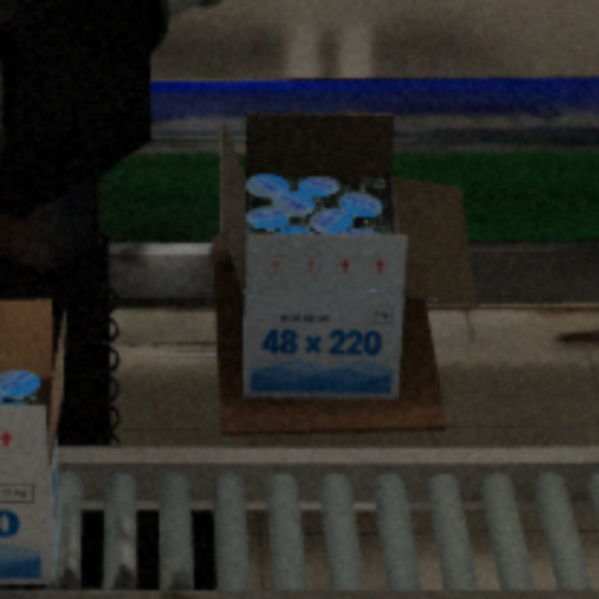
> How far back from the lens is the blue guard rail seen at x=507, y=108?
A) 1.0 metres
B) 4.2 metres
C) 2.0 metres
B
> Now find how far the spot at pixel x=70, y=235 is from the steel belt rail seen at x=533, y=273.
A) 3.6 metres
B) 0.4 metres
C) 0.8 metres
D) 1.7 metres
C
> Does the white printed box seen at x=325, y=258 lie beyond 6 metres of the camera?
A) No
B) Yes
A
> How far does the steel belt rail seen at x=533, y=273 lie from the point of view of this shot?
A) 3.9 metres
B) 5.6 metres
A
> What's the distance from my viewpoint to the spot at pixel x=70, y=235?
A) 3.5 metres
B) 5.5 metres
A
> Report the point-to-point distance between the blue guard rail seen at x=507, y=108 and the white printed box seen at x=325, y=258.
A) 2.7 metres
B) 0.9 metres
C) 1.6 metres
B
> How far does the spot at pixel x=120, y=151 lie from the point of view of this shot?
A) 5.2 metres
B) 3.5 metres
B
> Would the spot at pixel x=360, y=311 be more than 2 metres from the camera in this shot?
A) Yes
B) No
A
